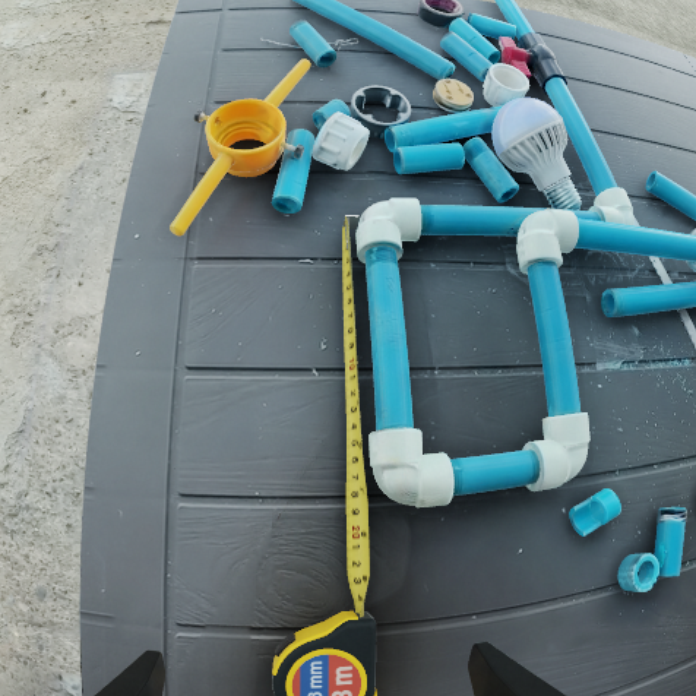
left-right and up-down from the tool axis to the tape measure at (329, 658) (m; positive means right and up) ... (0.01, -0.09)
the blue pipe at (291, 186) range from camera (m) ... 0.34
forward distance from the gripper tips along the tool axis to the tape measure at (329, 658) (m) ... 0.09
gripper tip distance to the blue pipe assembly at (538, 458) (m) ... 0.20
